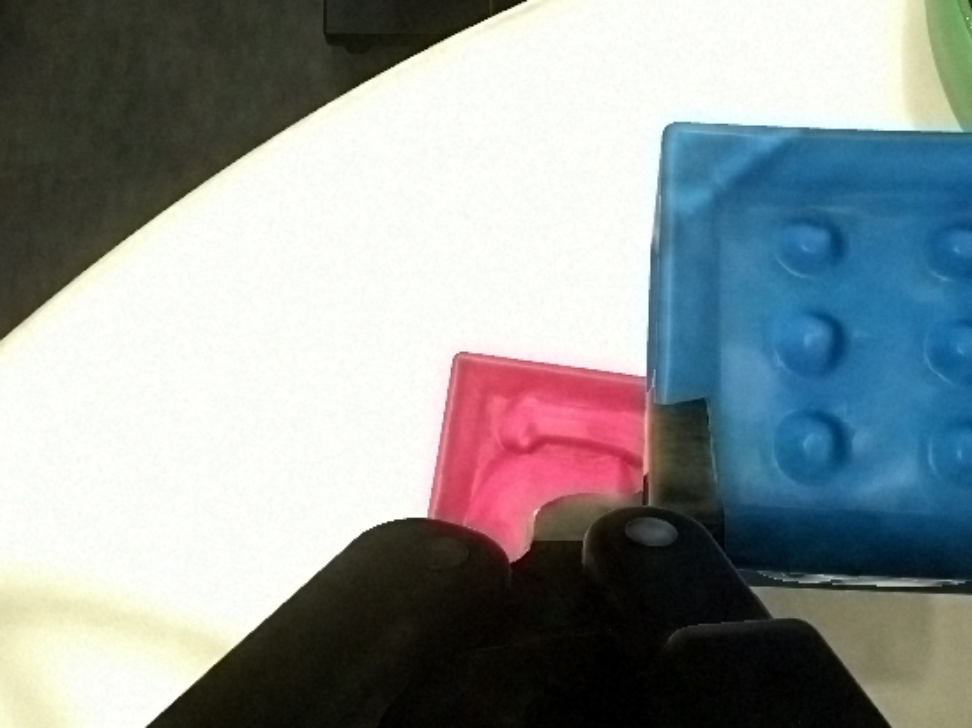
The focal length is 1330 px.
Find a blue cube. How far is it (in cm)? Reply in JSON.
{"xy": [852, 419], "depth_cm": 15.8}
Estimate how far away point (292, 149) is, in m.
0.31
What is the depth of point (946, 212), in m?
0.17
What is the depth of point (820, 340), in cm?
15.7
